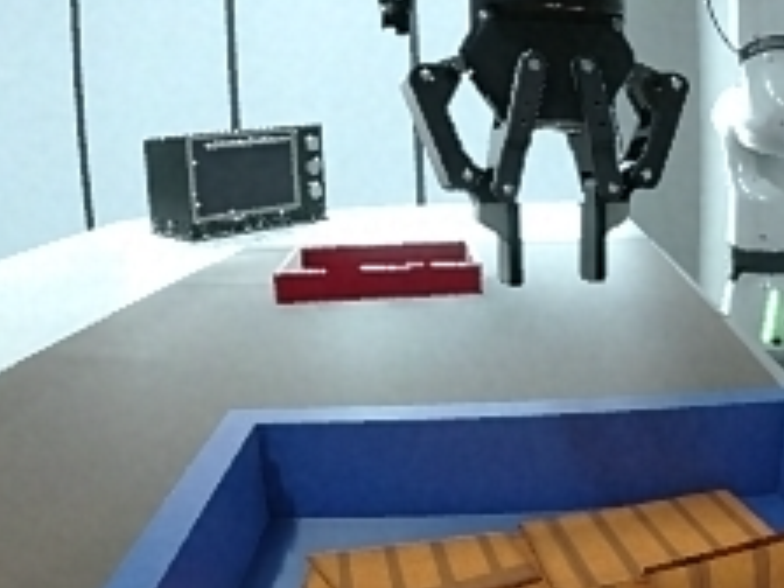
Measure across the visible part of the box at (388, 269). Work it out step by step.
Physical span ≈ 28.0 cm
Edge pixels: (273, 276), (482, 265)
Span in pixels = √((482 − 273)² + (276 − 265)²) = 209 px
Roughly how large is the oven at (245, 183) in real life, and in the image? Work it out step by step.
Physical span ≈ 42.5 cm
Edge pixels: (147, 192), (325, 176)
Span in pixels = √((325 − 147)² + (192 − 176)²) = 179 px
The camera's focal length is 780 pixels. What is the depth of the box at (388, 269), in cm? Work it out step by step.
Distance from the camera = focal length × physical span ÷ span in pixels = 780 × 28.0 ÷ 209 = 104.5 cm
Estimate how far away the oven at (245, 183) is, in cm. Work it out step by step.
Distance from the camera = focal length × physical span ÷ span in pixels = 780 × 42.5 ÷ 179 = 185.2 cm
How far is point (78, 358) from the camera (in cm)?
81.5
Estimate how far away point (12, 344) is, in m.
0.88
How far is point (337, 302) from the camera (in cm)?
103.1
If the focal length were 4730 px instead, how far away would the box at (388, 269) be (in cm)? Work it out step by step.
Distance from the camera = focal length × physical span ÷ span in pixels = 4730 × 28.0 ÷ 209 = 633.7 cm
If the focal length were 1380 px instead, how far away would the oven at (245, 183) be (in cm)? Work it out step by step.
Distance from the camera = focal length × physical span ÷ span in pixels = 1380 × 42.5 ÷ 179 = 327.7 cm
